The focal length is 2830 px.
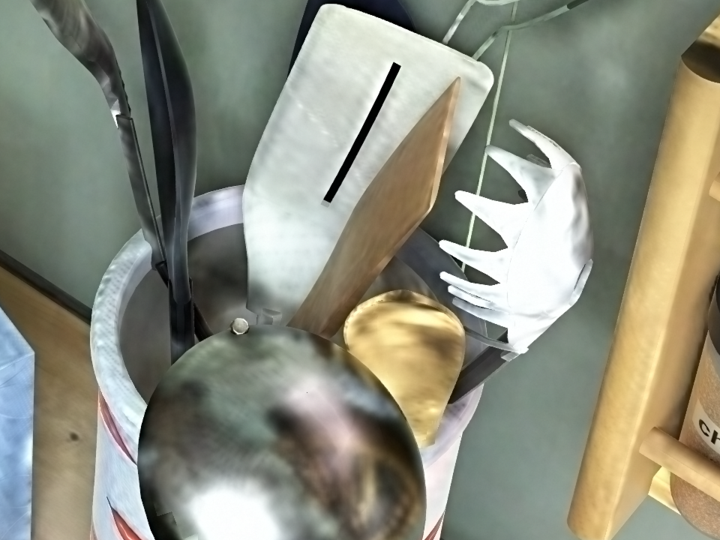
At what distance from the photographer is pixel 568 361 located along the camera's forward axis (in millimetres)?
1064

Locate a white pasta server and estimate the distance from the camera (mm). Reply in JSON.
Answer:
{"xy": [540, 263], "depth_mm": 894}

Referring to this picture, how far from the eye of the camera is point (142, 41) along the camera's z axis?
1.012m

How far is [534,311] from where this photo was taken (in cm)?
92.0

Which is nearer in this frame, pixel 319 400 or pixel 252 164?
pixel 319 400

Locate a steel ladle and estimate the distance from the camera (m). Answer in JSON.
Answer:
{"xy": [292, 466], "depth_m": 0.832}

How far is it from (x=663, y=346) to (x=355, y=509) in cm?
11.1

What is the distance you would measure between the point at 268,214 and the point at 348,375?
19.0 centimetres

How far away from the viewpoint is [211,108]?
1.100 metres

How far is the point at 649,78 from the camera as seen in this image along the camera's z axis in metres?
0.943

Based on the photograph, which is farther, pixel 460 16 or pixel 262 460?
pixel 460 16

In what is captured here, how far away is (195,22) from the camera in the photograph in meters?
1.072

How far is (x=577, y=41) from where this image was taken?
953 mm

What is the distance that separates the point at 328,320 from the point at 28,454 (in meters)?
0.202

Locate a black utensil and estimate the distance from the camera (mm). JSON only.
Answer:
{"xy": [181, 118], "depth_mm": 967}

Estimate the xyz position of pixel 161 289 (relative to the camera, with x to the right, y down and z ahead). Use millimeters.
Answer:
(-75, 7, 1066)

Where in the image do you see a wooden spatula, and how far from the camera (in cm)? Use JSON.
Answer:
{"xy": [415, 182], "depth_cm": 92.5}

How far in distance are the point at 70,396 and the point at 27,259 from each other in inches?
2.93

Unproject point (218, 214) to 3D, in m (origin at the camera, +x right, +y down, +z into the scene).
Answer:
(-0.053, -0.021, 1.057)

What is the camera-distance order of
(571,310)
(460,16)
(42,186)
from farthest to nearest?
(42,186)
(571,310)
(460,16)

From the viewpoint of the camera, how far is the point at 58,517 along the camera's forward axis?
46.11 inches
